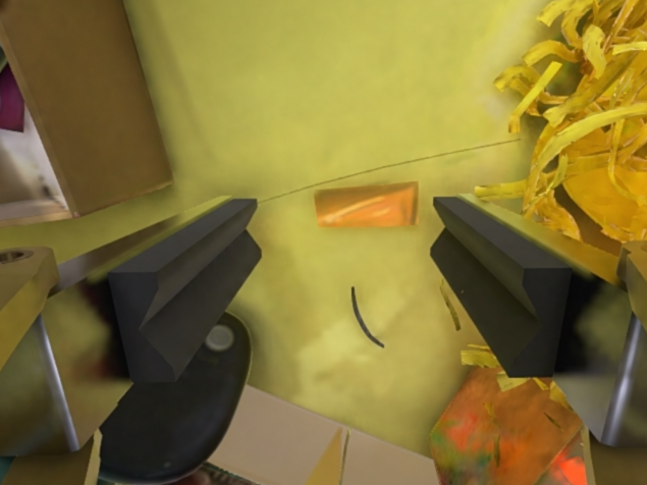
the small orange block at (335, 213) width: 1.6 cm.
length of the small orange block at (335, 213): 3.9 cm.
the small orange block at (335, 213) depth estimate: 14.2 cm.
